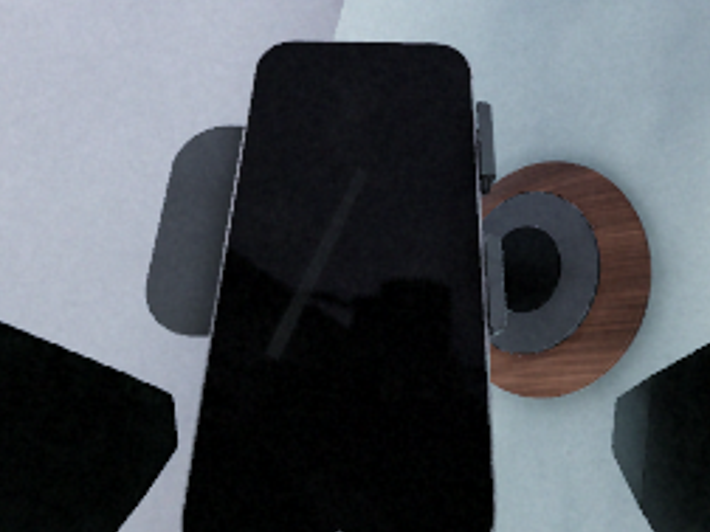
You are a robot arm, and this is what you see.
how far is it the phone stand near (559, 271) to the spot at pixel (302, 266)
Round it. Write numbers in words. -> ten centimetres
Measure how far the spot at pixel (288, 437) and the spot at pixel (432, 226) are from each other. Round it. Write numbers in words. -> six centimetres
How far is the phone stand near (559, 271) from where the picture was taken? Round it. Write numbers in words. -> eighteen centimetres
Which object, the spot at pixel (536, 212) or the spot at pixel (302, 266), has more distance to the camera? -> the spot at pixel (536, 212)
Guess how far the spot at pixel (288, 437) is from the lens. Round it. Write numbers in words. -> thirteen centimetres
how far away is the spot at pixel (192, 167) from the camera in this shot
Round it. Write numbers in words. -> sixteen centimetres
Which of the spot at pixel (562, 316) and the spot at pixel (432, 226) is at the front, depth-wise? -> the spot at pixel (432, 226)
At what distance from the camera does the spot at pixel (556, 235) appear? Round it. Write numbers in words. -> nineteen centimetres
